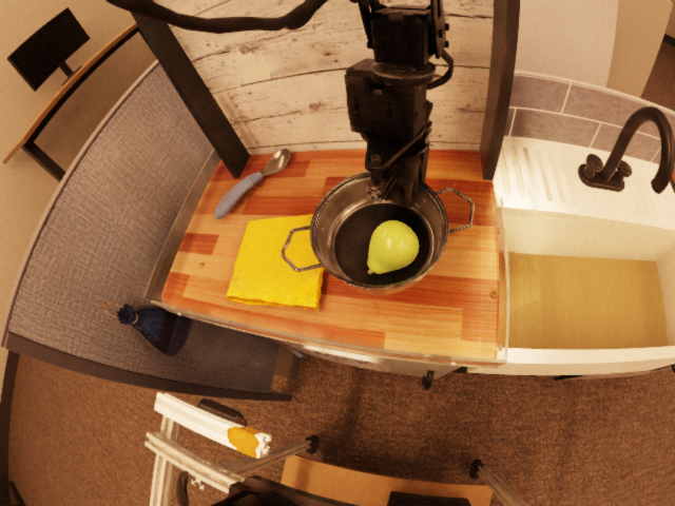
[request] How much farther into the scene does the point at (429, 443) lie than the spoon at (274, 162)?
[reply] The gap is 22.0cm.
[request] I want to know how far the pear at (388, 257) is from the camera.
[reply] 19.6cm from the camera.
[request] Can you tell how far the point at (441, 390) is from the camera?
[reply] Its depth is about 66.9cm.
[request] How far away does the point at (413, 416) sit from the point where this was shot?
[reply] It's about 65.5cm away.
[request] Estimate the real-world distance between the pear at (388, 257) and the point at (429, 443).
[reply] It comes to 66.0cm.
[request] how far away is the point at (226, 346) from the camera in this shot
[reply] It's 51.0cm away.
